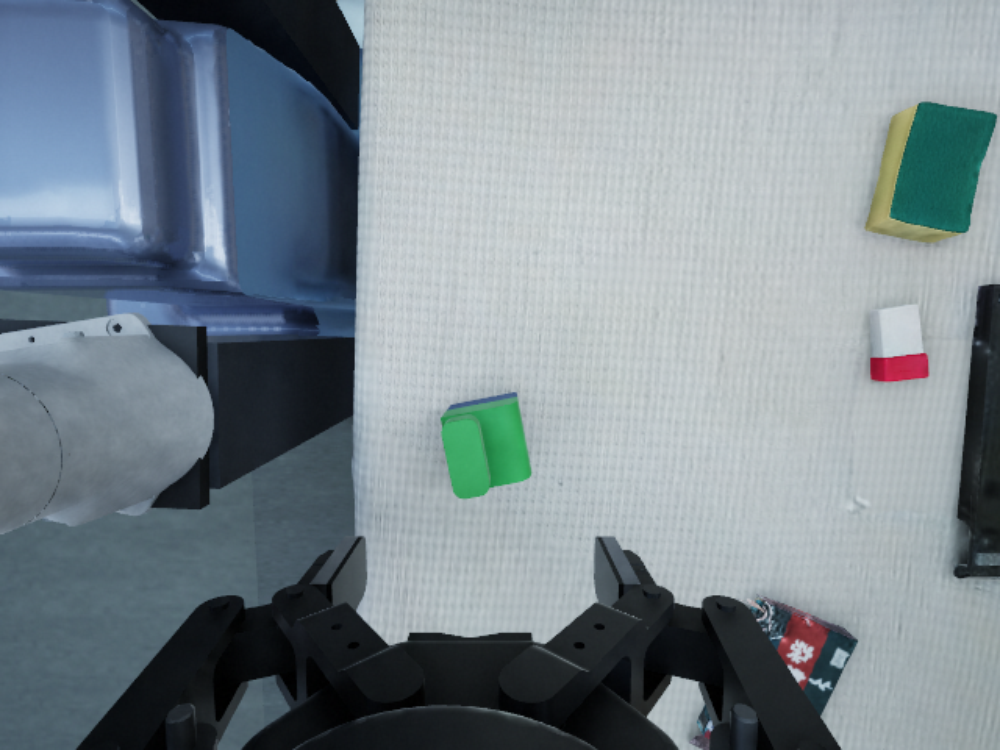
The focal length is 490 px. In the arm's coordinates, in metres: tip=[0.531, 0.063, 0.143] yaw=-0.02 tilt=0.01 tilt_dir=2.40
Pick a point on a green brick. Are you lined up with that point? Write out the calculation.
Green brick: pixel (489, 457)
Where the gripper would land: (493, 439)
Offset right in the picture ~ -0.003 m
Offset up in the picture ~ -0.013 m
Picture right, in the arm's axes = (cos(yaw), sin(yaw)) = (cos(-0.02), sin(-0.02)) = (1.000, -0.020)
Picture up, in the arm's axes = (-sin(yaw), cos(yaw)) = (0.020, 1.000)
Move = offset right * picture right + offset up * picture up = -0.003 * (1.000, -0.020) + (-0.013) * (0.020, 1.000) = (-0.003, -0.013) m
Target = tip + move = (0.531, 0.063) + (-0.003, -0.013) = (0.528, 0.050) m
Length of the move = sqrt((-0.003)**2 + (-0.013)**2) = 0.013 m
Lined up (within 0.02 m)? 0.013 < 0.02, so yes
